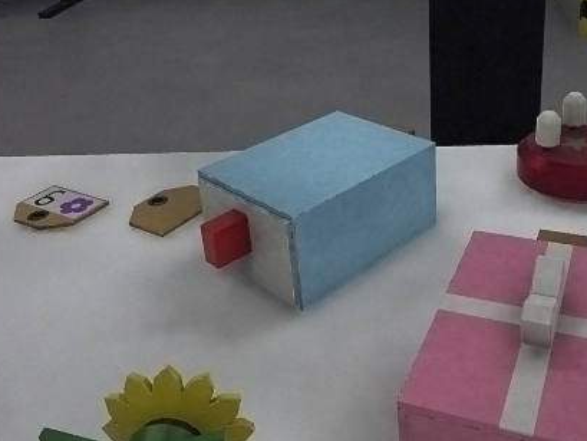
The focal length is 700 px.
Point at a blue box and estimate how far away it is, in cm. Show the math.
Position in the image: (323, 170)
Opposite edges: (205, 259), (436, 162)
Span in pixels = √((436 - 205)² + (259 - 162)²) = 251 px
Physical span ≈ 13.5 cm
Distance from the camera = focal length × physical span / span in pixels = 700 × 13.5 / 251 = 37.6 cm
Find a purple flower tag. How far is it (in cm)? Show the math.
Position in the image: (52, 209)
Opposite edges: (14, 212), (106, 199)
Span in pixels = √((106 - 14)² + (212 - 199)²) = 93 px
Physical span ≈ 5.6 cm
Distance from the camera = focal length × physical span / span in pixels = 700 × 5.6 / 93 = 42.2 cm
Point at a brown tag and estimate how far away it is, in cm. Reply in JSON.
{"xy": [187, 200], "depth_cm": 45.1}
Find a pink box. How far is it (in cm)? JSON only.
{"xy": [531, 378], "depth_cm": 22.5}
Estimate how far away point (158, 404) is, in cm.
17.0
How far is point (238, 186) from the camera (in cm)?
35.5
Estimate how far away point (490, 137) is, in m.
0.97
